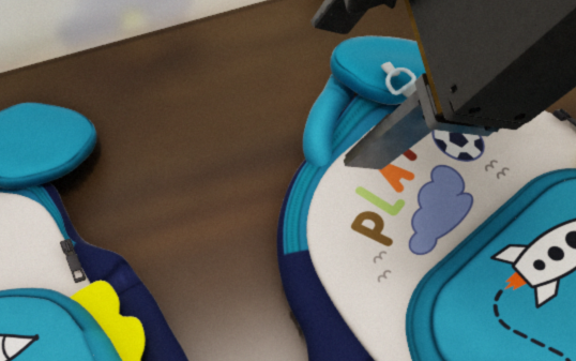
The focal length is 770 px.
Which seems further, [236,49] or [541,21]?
[236,49]

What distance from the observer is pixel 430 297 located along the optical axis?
1.597ft

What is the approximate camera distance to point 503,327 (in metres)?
0.47

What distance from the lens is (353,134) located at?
572 mm

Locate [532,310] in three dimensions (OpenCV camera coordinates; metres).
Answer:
(0.151, 0.080, 0.475)

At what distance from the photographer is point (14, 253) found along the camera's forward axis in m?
0.52

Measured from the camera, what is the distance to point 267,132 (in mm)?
623

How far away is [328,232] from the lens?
53.2cm

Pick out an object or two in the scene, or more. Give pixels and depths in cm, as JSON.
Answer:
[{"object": "blue backpack", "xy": [452, 354], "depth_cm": 46.8}]

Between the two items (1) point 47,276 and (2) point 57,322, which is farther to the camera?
(1) point 47,276

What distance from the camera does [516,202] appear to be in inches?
20.31

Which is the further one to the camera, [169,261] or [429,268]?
[169,261]

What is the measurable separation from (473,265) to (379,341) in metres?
0.08

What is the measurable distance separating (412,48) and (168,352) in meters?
0.30

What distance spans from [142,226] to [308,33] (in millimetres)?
231

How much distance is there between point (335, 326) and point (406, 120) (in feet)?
0.58

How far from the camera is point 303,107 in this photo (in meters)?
0.64

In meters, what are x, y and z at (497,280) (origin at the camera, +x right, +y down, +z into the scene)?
(0.133, 0.063, 0.487)
